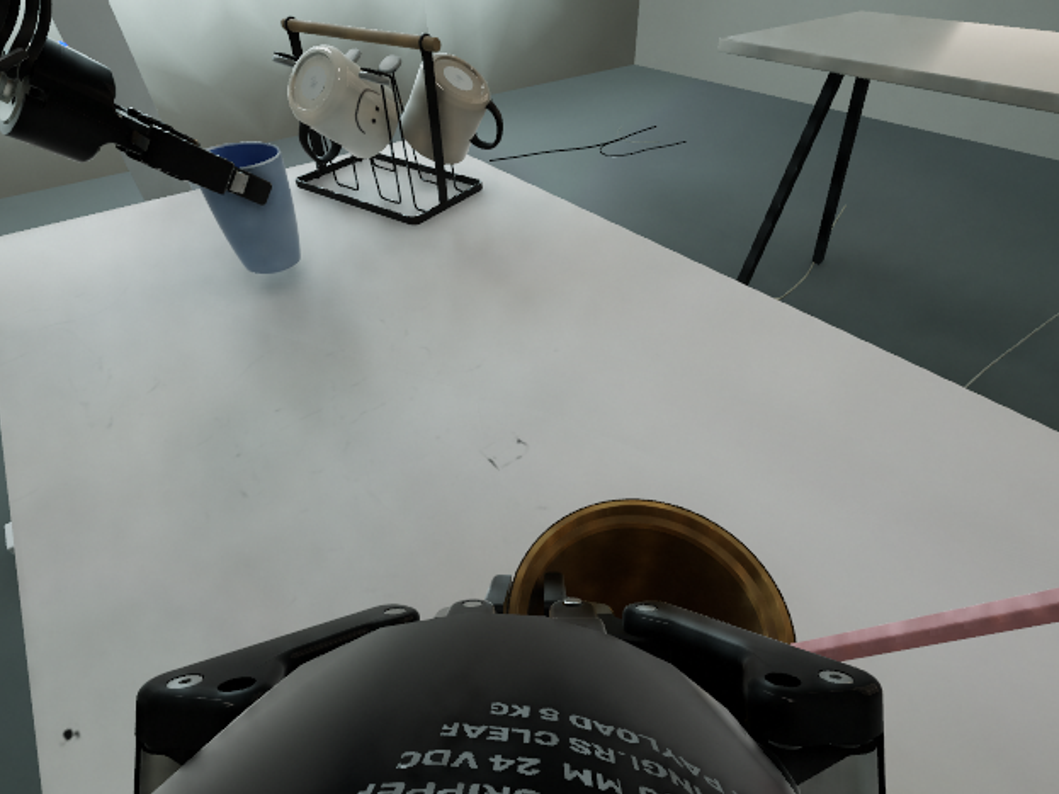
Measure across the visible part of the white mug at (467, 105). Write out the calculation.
Physical size ~ 6.6 cm
Endpoints: (438, 109), (492, 103)
Size in pixels = sqrt((492 - 438)**2 + (109 - 103)**2) = 54 px
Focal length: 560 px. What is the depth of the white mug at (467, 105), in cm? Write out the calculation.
Distance = focal length * physical size / size in pixels = 560 * 6.6 / 54 = 68.4 cm
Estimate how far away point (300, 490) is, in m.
0.373
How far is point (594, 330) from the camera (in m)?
0.507
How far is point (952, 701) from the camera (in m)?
0.271
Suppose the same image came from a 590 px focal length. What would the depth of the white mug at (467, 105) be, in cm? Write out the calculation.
Distance = focal length * physical size / size in pixels = 590 * 6.6 / 54 = 72.1 cm
